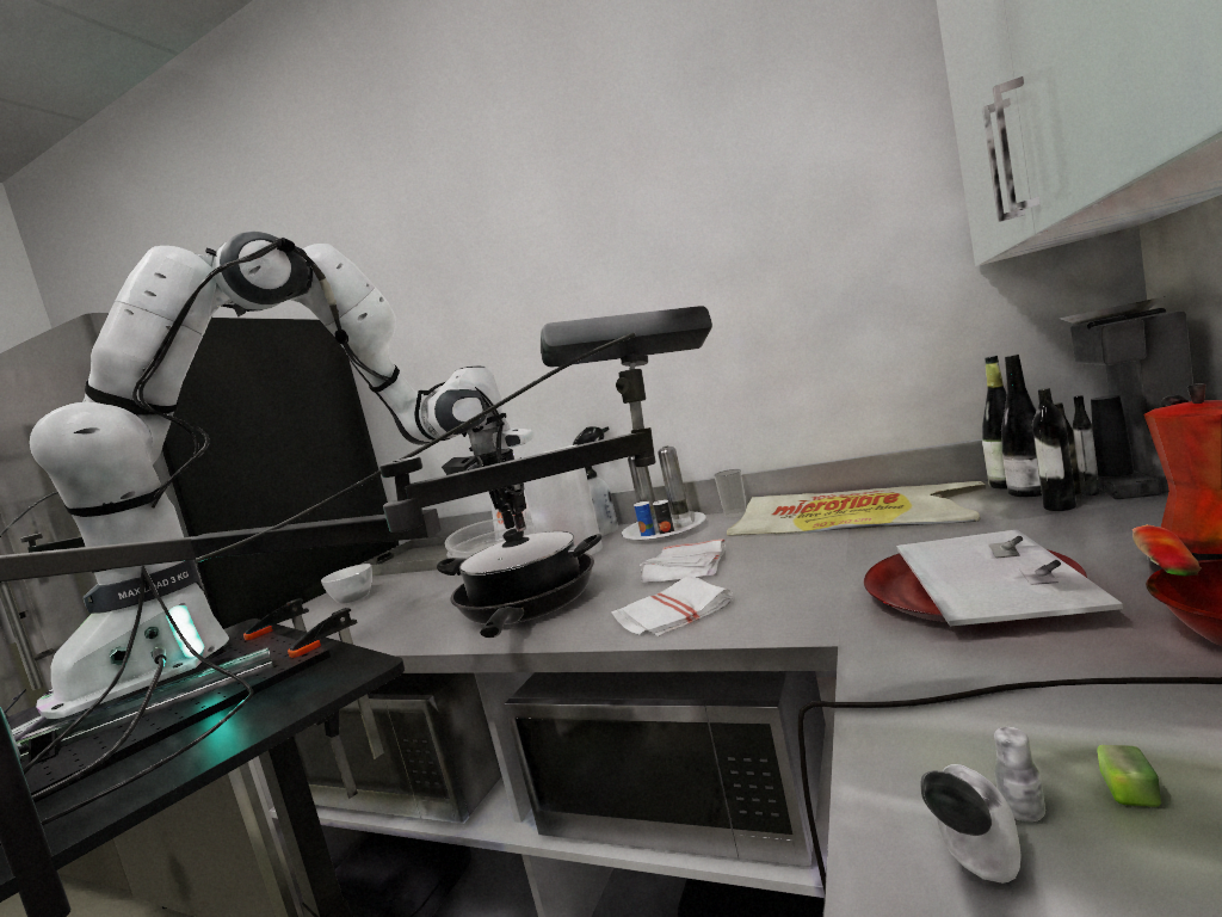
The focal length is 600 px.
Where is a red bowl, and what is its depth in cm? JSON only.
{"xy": [1190, 590], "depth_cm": 70.3}
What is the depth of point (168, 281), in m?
0.848
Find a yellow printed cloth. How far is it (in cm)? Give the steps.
Location: (901, 512)
Edge pixels: (741, 518), (955, 503)
Size in pixels = √((955 - 741)² + (518 - 503)²) = 215 px
Physical size ≈ 47.1 cm
Depth = focal length × physical size / size in pixels = 600 × 47.1 / 215 = 131.4 cm
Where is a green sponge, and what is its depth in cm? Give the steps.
Location: (1125, 759)
Edge pixels: (1129, 746), (1129, 804)
Size in pixels = 804 - 746 = 58 px
Physical size ≈ 4.6 cm
Depth = focal length × physical size / size in pixels = 600 × 4.6 / 58 = 47.6 cm
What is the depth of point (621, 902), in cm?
142.8
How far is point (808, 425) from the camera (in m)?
1.554
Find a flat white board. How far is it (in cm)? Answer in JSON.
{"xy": [1004, 568], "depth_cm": 86.5}
